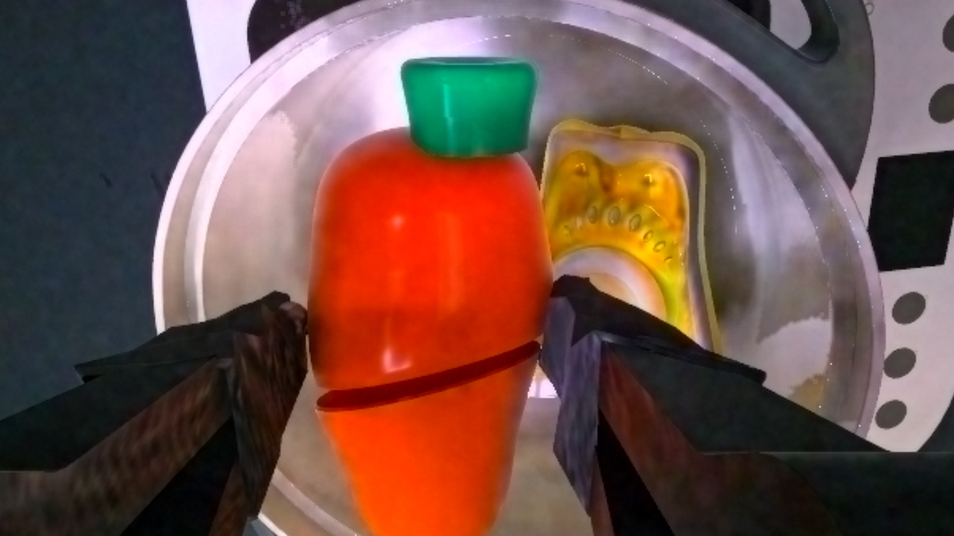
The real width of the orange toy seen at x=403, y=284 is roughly 3.3 centimetres.
